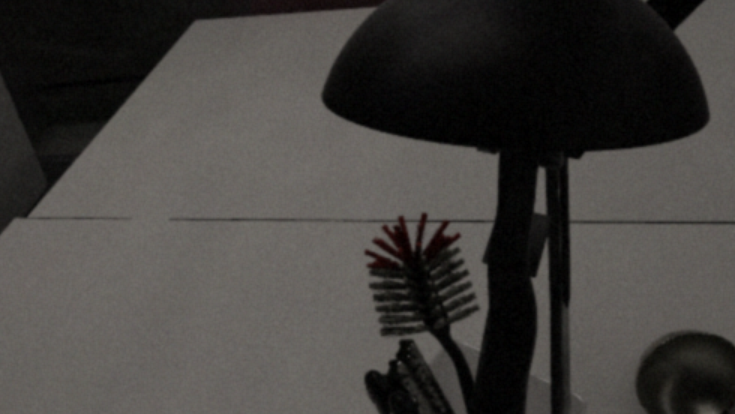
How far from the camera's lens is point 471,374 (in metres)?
0.528

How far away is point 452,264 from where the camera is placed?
19.14 inches

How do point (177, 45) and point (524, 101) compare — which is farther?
point (177, 45)

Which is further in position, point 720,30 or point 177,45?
point 177,45

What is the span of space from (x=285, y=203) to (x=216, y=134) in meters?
0.253

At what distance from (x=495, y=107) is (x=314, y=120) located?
1.013 meters

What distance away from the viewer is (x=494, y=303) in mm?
342

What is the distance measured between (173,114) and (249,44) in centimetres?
29.8

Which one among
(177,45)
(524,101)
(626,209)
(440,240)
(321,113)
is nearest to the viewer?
(524,101)

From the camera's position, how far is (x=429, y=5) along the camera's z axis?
159mm

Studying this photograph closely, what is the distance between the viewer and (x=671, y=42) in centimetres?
16.0

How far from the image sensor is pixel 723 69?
3.693ft

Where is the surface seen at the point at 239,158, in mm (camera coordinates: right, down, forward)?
(-199, -76, 1074)

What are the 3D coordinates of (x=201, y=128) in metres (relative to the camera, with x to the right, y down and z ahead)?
(-0.281, -0.133, 1.166)

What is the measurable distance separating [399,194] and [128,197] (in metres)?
0.403

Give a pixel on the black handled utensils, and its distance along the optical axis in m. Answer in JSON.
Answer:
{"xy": [393, 402], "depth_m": 0.419}

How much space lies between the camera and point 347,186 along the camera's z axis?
981 millimetres

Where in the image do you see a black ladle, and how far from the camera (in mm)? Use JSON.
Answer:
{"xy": [428, 65], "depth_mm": 150}

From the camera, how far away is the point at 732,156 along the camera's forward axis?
943mm
